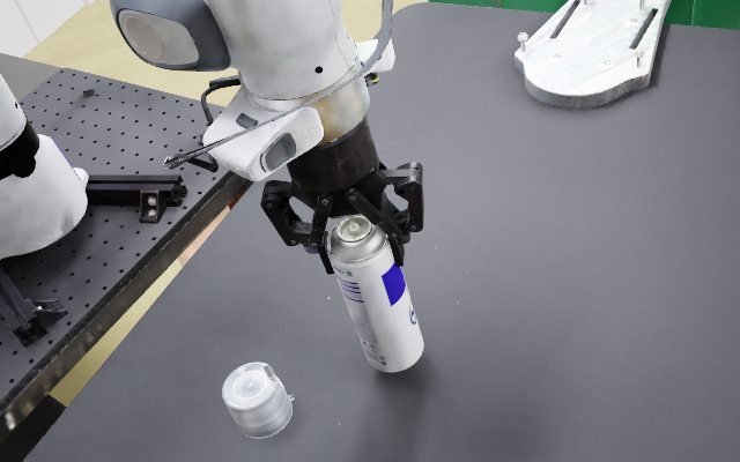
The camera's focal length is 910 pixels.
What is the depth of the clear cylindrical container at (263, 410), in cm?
91.0
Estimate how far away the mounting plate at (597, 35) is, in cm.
119.4
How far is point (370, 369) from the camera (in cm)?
94.5
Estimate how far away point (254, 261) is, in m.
1.10
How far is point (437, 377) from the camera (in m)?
0.92
